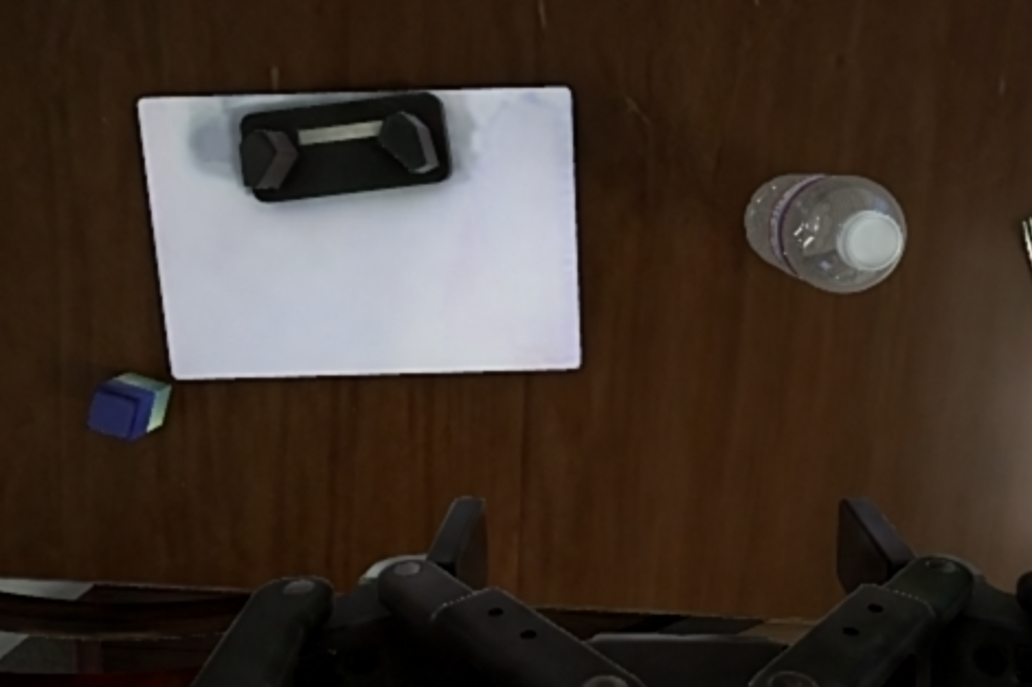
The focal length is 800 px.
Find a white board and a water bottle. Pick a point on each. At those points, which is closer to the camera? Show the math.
White board: at (407, 266), depth: about 57.0 cm
Water bottle: at (795, 222), depth: about 41.9 cm
Depths: 41.9 < 57.0
Answer: water bottle
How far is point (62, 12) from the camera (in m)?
0.546
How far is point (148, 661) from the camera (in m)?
1.464
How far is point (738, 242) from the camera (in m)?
0.576
